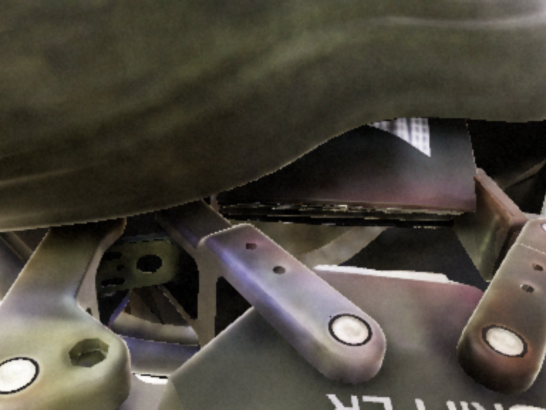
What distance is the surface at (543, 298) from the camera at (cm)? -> Its depth is about 9 cm.
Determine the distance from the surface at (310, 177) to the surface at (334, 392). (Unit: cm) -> My estimate is 9 cm.
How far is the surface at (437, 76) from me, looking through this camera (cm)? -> About 12 cm.
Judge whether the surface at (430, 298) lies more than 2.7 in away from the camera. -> Yes
